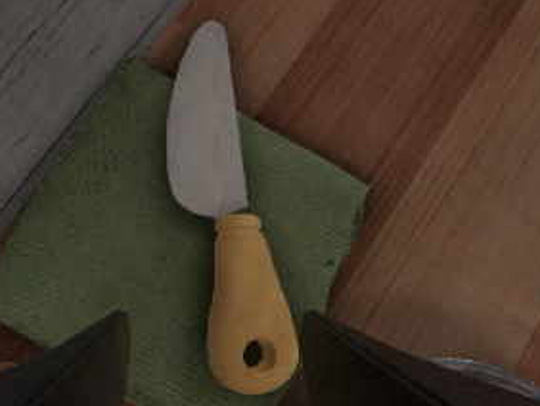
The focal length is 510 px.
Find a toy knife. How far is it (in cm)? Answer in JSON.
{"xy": [198, 186], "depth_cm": 17.1}
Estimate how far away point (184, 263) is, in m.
0.173
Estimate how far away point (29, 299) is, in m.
0.172
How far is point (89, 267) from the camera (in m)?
0.173
